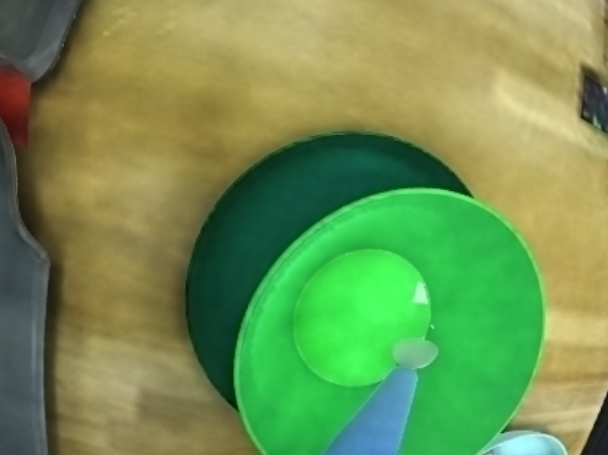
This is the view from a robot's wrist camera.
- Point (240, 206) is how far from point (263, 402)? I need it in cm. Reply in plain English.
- Looks like 10.1 centimeters.
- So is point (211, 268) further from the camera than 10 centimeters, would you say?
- Yes.
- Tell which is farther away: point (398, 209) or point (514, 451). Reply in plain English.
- My answer is point (514, 451).
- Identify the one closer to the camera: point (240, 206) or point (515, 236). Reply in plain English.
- Point (515, 236) is the nearer one.
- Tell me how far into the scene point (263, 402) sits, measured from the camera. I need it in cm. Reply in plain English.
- Close to 17.8 centimeters.
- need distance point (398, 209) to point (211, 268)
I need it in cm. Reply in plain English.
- Around 10.5 centimeters.
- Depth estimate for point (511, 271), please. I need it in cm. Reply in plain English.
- Point (511, 271) sits about 19.0 centimeters away.
